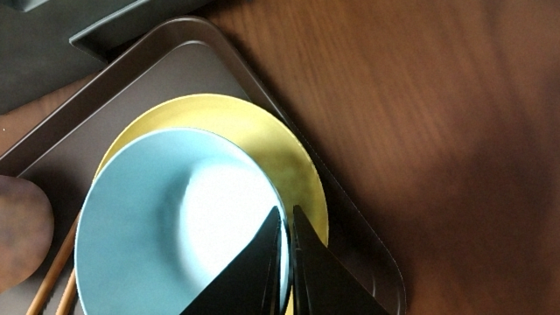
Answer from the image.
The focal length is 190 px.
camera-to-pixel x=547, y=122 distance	12.7 centimetres.
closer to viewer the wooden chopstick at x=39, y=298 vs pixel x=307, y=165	Pixel x=307, y=165.
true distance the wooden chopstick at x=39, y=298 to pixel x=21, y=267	3.8 centimetres.
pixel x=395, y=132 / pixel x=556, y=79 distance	11.0 centimetres.
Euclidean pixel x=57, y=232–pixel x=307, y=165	24.4 centimetres.
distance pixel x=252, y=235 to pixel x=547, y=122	21.6 centimetres.
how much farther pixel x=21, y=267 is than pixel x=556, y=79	2.4 centimetres.
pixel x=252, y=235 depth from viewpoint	12.5 centimetres.
